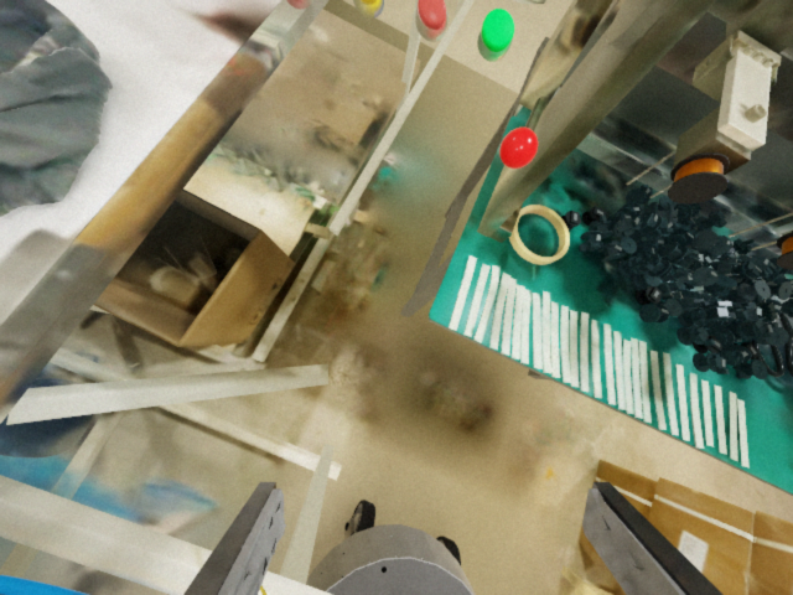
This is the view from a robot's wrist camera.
What's the horizontal offset of the spot at pixel (475, 336) from the tool tip in this view? (in mm) Tell me briefly. Roughly 104 mm right for the spot at pixel (475, 336).
Relative to my fingertips, how far to the side is the spot at pixel (46, 143)? (in mm) Tell me briefly. Just about 301 mm left.
How far is the spot at pixel (46, 143) displaced vertically from the end effector's aim, in the end effector frame? (in mm) Answer in a sentence. Go 162 mm up.
how much the gripper must go left-right, up-down and front-back for touching the spot at pixel (16, 92)? (in mm) Answer in a sentence. You'd move 318 mm left, 200 mm up and 175 mm forward.
Please estimate how far the spot at pixel (46, 143) lies ahead of the gripper tips along its pointing axis. (in mm) Tell me briefly. The spot at pixel (46, 143): 173 mm.
